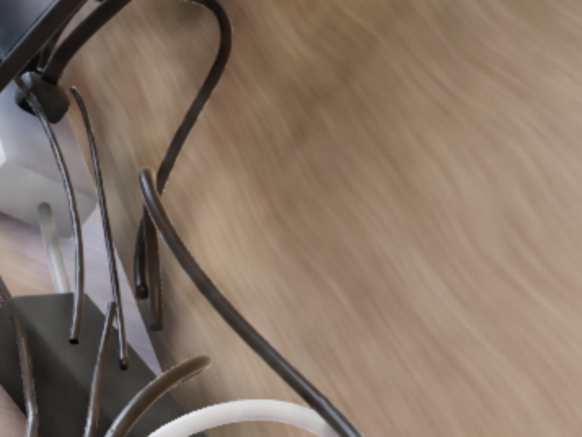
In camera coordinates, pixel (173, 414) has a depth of 50 cm.
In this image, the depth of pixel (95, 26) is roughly 62 cm.
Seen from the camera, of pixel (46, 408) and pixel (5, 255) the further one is pixel (5, 255).
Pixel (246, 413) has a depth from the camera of 42 cm.
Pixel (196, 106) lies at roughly 62 cm from the camera.
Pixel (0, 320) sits 49 cm from the camera.
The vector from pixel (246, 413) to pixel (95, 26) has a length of 26 cm.
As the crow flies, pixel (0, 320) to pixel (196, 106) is 17 cm.
